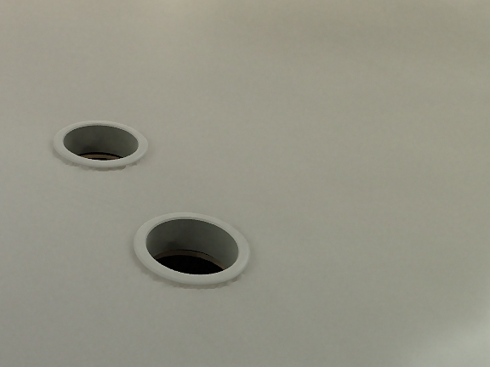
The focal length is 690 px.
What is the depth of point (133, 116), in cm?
51.7
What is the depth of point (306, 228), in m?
0.41
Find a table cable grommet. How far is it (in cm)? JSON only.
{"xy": [160, 233], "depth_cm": 40.0}
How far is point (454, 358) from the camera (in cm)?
32.7
